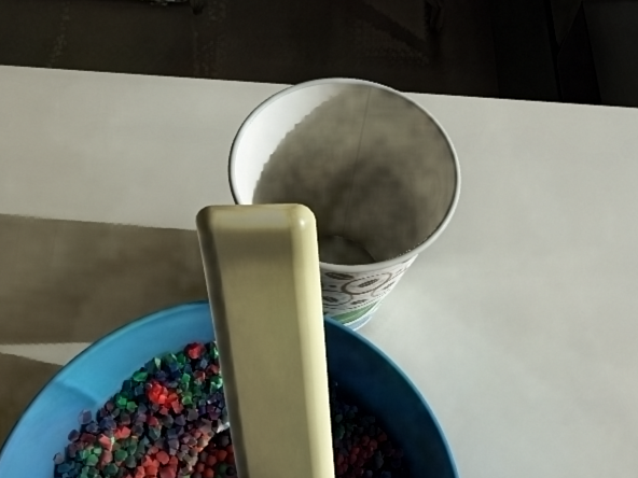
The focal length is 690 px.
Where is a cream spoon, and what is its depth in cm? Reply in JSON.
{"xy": [286, 375], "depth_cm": 7.3}
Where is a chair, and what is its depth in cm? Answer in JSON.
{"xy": [157, 1], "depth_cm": 145.0}
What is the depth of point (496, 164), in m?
0.41
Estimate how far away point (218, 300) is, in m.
0.07
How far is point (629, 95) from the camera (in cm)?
79.8
